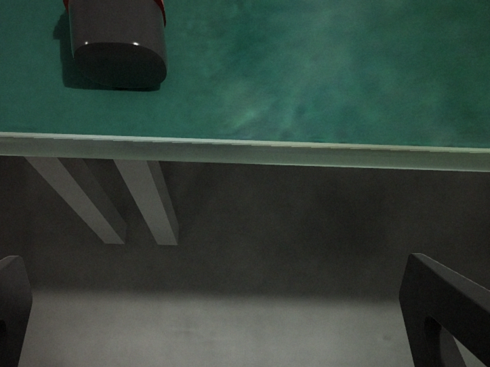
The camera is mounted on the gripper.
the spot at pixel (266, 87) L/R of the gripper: Right
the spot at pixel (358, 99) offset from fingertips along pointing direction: 0.18 m
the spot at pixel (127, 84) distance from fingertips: 0.18 m
